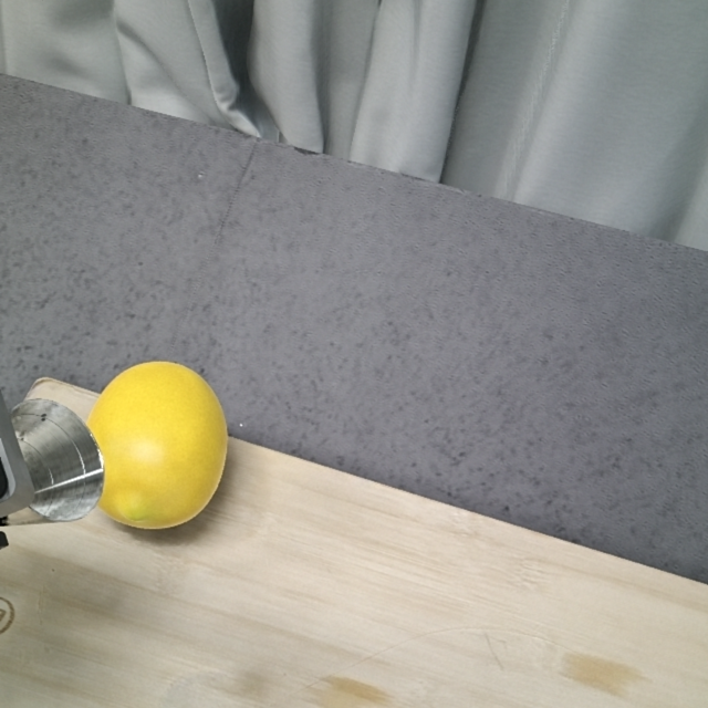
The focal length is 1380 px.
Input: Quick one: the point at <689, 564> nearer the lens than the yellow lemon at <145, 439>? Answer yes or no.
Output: no
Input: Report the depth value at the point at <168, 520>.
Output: The point at <168, 520> is at a depth of 61.0 cm.
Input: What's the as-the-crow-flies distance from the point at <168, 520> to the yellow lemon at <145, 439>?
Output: In the real scene, the point at <168, 520> and the yellow lemon at <145, 439> are separated by 3.9 cm, point to point.
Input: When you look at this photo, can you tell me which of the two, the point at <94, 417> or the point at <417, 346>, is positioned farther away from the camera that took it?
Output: Of the pair the point at <94, 417> and the point at <417, 346>, the one farther out is the point at <417, 346>.
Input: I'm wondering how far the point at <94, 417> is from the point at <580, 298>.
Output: The estimated distance from the point at <94, 417> to the point at <580, 298> is 32.8 cm.
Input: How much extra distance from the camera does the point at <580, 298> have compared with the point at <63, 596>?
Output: Seen from the camera, the point at <580, 298> lies further off than the point at <63, 596> by about 21.2 cm.
